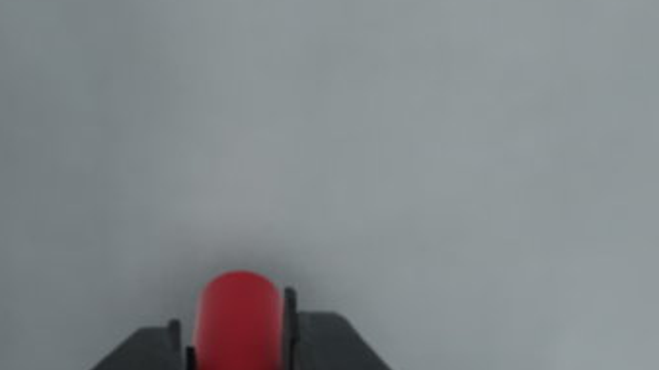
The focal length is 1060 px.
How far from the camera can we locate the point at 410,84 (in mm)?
131

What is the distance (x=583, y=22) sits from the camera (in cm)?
13.0

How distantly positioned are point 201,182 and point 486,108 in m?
0.037

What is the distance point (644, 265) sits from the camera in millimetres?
146

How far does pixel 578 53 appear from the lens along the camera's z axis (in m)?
0.131

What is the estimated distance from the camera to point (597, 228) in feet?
0.468

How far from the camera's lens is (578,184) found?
0.139 m

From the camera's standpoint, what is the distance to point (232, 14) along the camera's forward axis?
12.5cm

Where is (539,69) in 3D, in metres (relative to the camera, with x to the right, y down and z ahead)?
(0.025, -0.014, 0.132)

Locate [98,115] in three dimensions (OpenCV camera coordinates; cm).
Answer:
(-2.8, -0.9, 12.9)

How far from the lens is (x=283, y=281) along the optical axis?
142 mm

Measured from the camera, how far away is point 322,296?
144 millimetres

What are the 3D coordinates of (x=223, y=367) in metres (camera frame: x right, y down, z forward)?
(-0.011, 0.019, 0.110)

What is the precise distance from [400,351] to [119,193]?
0.149 feet
